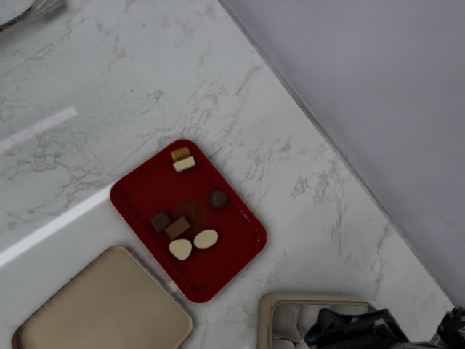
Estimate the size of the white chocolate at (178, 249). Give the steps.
Real size ≈ 3.5 cm
Endpoints: (169, 249), (191, 249)
Size in the image = 191 − 169 = 22 px
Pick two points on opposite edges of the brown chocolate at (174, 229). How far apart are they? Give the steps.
Real size ≈ 3.7 cm
Endpoints: (168, 234), (187, 221)
Size in the image = √((187 − 168)² + (234 − 221)²) = 23 px
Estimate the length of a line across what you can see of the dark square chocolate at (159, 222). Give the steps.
Real size ≈ 2.7 cm
Endpoints: (153, 226), (168, 217)
Size in the image = √((168 − 153)² + (226 − 217)²) = 17 px
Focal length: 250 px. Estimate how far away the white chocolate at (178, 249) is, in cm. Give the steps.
Distance = focal length × real size ÷ size in the image = 250 × 3.5 ÷ 22 = 39.8 cm
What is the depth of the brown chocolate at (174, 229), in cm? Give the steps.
Distance = focal length × real size ÷ size in the image = 250 × 3.7 ÷ 23 = 40.2 cm
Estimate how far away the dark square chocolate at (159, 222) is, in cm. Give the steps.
Distance = focal length × real size ÷ size in the image = 250 × 2.7 ÷ 17 = 39.7 cm
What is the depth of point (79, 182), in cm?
40.6
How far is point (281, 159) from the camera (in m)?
0.486
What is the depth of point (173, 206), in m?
0.422
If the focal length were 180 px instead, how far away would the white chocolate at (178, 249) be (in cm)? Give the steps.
Distance = focal length × real size ÷ size in the image = 180 × 3.5 ÷ 22 = 28.6 cm
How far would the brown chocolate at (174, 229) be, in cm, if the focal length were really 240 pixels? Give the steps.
Distance = focal length × real size ÷ size in the image = 240 × 3.7 ÷ 23 = 38.6 cm
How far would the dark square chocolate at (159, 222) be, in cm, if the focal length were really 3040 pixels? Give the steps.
Distance = focal length × real size ÷ size in the image = 3040 × 2.7 ÷ 17 = 482.8 cm
